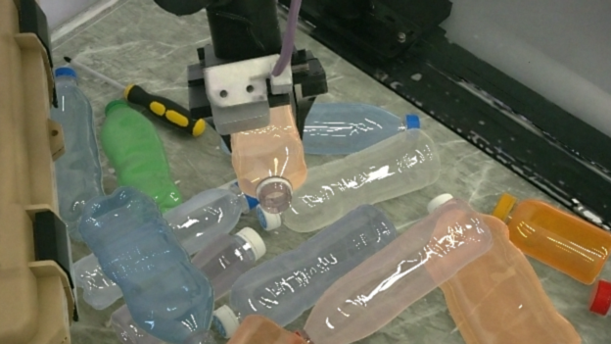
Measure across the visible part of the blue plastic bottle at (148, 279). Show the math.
Actual size: about 7.5 cm
Endpoints: (123, 297), (187, 253)
Apparent size = sqrt((187 - 123)^2 + (297 - 253)^2) = 78 px
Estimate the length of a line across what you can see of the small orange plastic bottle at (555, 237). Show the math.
Actual size: about 11.1 cm
Endpoints: (505, 212), (605, 262)
Apparent size = sqrt((605 - 505)^2 + (262 - 212)^2) = 112 px
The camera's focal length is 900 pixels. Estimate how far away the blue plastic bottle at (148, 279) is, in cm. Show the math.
Distance from the camera = focal length * actual size / apparent size = 900 * 7.5 / 78 = 86.5 cm
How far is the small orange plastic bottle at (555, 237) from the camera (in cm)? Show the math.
Distance from the camera = focal length * actual size / apparent size = 900 * 11.1 / 112 = 89.2 cm
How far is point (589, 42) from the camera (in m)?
1.157
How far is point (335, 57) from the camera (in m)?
1.129
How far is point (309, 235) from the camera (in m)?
0.977
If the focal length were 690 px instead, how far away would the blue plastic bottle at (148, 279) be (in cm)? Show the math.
Distance from the camera = focal length * actual size / apparent size = 690 * 7.5 / 78 = 66.3 cm
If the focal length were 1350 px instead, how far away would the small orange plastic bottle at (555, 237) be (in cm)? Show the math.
Distance from the camera = focal length * actual size / apparent size = 1350 * 11.1 / 112 = 133.8 cm
